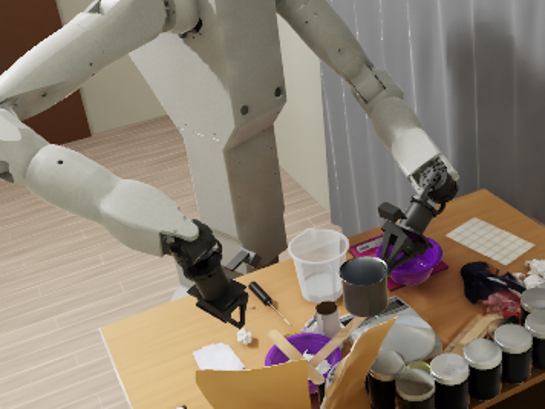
Quick one: point <213, 153> nearer the lens than the dark candle jar at <512, 368>?
=> no
Estimate the distance from the camera to the metal pouring pot at <372, 297>. Round it.
=> 1.5 m
I'm trying to figure out if point <167, 89> or point <377, 391> is closer to the camera. Which?
=> point <377, 391>
Compute the norm of the vector from the metal pouring pot at <372, 297> to point <161, 210>. Round it.
=> 0.5 m
distance from the dark candle jar at <512, 368> to point <213, 153>? Round it.
=> 0.9 m
Give an estimate of the distance between point <377, 391> and point <14, 147>. Round it.
=> 0.8 m
how far between point <167, 89> and point <94, 25>
Round it.
=> 0.4 m
